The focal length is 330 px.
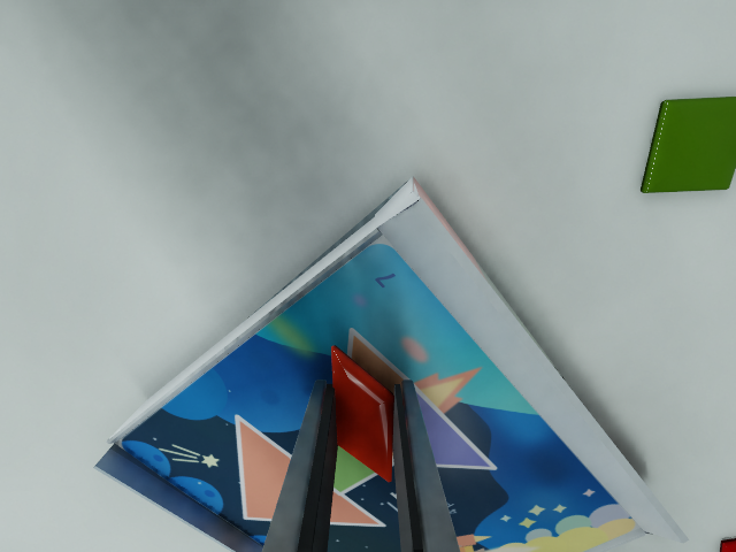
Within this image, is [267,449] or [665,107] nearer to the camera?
[665,107]

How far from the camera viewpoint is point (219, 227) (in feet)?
0.411

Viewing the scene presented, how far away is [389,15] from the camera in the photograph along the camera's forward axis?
10.2cm

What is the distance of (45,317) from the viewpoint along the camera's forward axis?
0.140 meters

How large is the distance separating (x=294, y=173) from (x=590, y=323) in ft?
0.442

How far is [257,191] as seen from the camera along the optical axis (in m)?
0.121

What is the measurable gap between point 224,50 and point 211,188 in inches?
1.76

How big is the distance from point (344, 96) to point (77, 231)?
0.376ft

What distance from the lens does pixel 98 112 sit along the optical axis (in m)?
0.112

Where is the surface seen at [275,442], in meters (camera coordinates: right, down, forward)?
(-0.037, 0.067, 0.132)

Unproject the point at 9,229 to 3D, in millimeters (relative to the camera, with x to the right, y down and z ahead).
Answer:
(-139, -18, 127)

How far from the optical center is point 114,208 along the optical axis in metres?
0.123

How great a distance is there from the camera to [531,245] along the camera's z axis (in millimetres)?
126

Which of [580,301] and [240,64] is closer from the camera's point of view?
[240,64]

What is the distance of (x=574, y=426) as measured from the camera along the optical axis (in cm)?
12.1

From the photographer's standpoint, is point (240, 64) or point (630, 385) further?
point (630, 385)

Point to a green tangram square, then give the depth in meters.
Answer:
(710, 162), 0.112 meters

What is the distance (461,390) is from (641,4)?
0.137 meters
